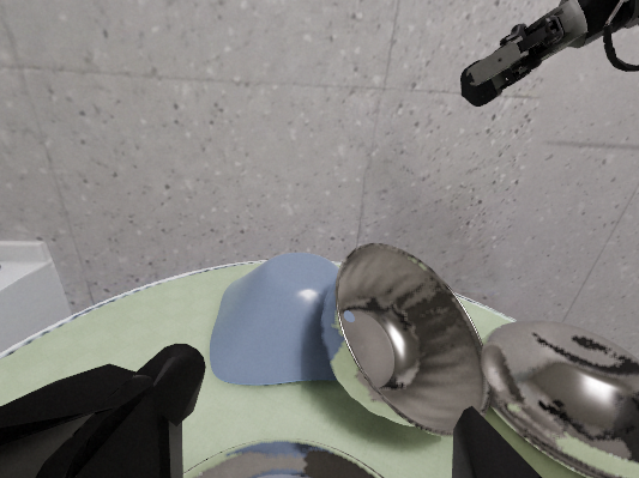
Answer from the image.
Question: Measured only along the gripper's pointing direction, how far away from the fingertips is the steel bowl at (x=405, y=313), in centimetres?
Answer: I'd say 20.0 cm.

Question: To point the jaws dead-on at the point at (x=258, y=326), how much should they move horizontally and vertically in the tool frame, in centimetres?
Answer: To center the point at (x=258, y=326) on the tool axis, the gripper moves 4.8 cm left and 4.7 cm down.

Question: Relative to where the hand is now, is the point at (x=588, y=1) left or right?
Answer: My answer: right.

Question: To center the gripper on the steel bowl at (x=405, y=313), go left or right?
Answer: Right.

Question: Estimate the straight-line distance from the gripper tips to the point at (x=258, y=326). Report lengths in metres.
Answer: Roughly 0.187 m.

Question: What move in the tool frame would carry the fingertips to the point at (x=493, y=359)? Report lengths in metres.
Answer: In the gripper's own frame, the offset from the fingertips to the point at (x=493, y=359) is 0.137 m right, 0.053 m down and 0.128 m forward.

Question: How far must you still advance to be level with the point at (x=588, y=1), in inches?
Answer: Looks like 8.9 in.

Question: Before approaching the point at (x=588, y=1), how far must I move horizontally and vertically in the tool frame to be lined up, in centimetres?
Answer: The in-plane displacement from the gripper axis to the point at (x=588, y=1) amounts to 27.9 cm right and 26.9 cm up.

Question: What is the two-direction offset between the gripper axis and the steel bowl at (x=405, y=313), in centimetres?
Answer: The gripper should go 9.8 cm right and 4.4 cm down.

